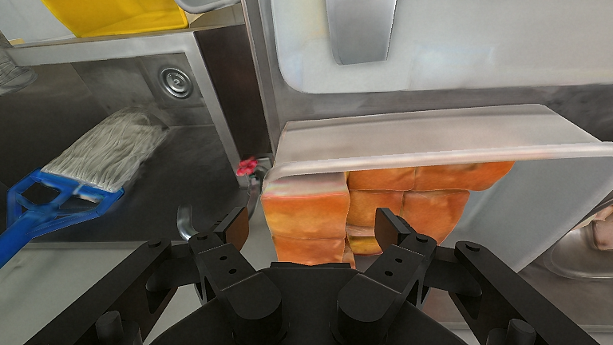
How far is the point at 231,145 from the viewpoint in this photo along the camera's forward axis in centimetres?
47.0

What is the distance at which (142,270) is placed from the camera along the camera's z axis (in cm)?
7.8

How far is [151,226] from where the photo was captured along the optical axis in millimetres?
491

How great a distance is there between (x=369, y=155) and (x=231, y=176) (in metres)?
0.480

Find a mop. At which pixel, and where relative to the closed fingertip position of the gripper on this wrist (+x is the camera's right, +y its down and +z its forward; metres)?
[111,163], offset (-0.484, -0.054, 0.384)

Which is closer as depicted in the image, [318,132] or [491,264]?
[491,264]

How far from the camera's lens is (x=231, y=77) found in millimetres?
473

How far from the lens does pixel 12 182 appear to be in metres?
0.580

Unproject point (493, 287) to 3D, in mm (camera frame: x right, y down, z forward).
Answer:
(60, 37, 70)

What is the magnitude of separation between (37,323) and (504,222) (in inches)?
30.93

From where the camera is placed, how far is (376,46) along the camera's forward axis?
18.4 cm

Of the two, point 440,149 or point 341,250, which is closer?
point 440,149

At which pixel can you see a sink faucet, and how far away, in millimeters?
(258,179), 471 millimeters

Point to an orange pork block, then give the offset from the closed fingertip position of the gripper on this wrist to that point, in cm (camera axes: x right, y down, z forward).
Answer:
(326,193), offset (1.4, -1.2, 4.2)

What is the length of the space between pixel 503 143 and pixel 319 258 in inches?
8.65

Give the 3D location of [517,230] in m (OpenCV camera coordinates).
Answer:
(0.294, 0.081, 0.302)

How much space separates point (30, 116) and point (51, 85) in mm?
121

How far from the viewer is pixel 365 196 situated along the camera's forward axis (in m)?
0.282

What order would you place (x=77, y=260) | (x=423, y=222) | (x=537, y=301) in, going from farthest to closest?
(x=77, y=260) > (x=423, y=222) > (x=537, y=301)

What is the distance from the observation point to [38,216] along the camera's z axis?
43.1 cm
